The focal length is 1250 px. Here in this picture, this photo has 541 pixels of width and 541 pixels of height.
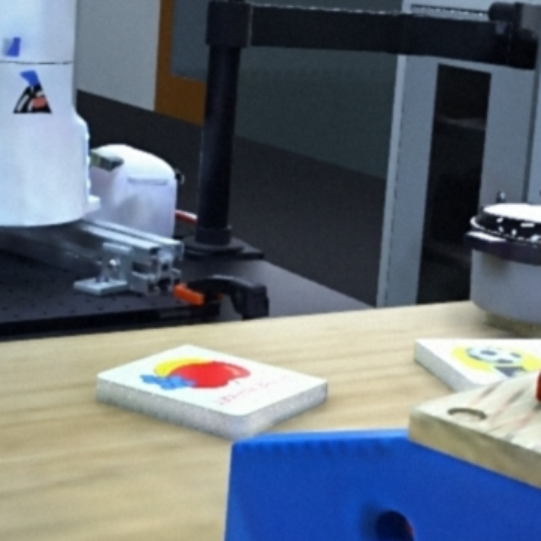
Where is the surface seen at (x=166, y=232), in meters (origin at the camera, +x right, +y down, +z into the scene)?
(-0.112, -0.041, 1.354)

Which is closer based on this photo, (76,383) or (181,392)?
(181,392)

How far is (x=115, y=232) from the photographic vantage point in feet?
3.871

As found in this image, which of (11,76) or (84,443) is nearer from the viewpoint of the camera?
(84,443)

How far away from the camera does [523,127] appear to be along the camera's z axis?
206.3cm

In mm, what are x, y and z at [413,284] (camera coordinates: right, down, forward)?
(275, 27, 2425)

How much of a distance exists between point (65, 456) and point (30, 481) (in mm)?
35

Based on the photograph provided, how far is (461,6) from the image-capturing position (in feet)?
7.472

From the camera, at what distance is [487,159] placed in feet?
7.107

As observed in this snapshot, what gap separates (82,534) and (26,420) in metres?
0.141

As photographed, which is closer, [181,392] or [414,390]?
[181,392]

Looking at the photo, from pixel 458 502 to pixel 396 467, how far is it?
21mm

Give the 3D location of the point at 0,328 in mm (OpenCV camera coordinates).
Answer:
(-217, 46, 1017)

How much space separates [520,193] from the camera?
207.9cm

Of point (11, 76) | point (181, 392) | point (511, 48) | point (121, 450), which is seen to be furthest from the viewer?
point (511, 48)

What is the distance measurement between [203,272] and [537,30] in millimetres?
413

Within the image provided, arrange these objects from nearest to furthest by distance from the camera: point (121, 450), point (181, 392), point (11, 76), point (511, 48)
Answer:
1. point (121, 450)
2. point (181, 392)
3. point (11, 76)
4. point (511, 48)

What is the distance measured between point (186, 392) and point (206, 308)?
43.7 cm

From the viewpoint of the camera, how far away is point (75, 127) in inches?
44.69

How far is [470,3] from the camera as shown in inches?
88.87

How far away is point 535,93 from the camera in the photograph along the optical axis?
6.687 feet

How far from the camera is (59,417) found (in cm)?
67.6

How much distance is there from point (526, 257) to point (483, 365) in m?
0.125
